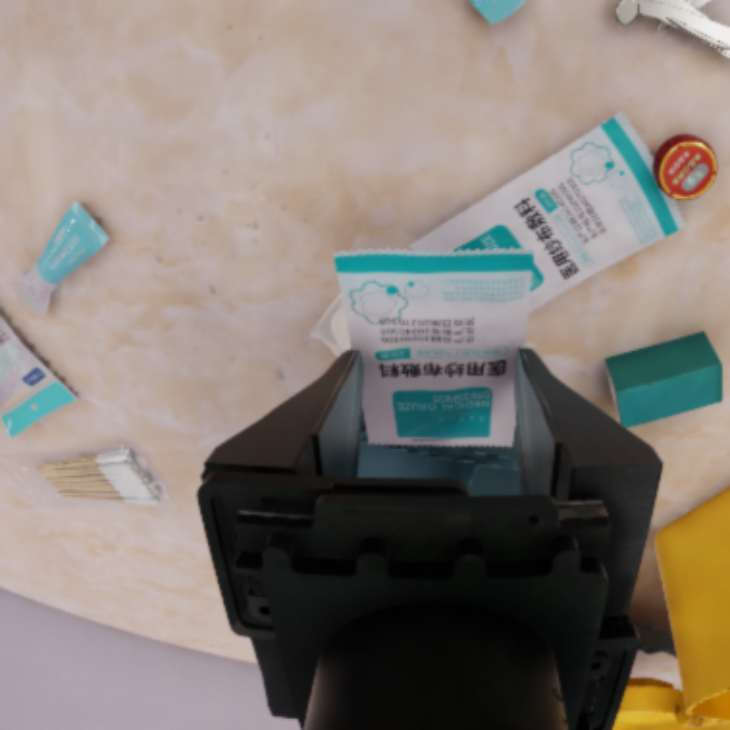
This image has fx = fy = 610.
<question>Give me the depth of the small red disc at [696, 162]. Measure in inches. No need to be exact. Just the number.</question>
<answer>8</answer>
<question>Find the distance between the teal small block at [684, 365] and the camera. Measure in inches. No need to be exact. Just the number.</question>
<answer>10</answer>
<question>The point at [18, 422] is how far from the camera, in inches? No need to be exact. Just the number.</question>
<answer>14</answer>
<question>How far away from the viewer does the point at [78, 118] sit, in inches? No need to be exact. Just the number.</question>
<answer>9</answer>
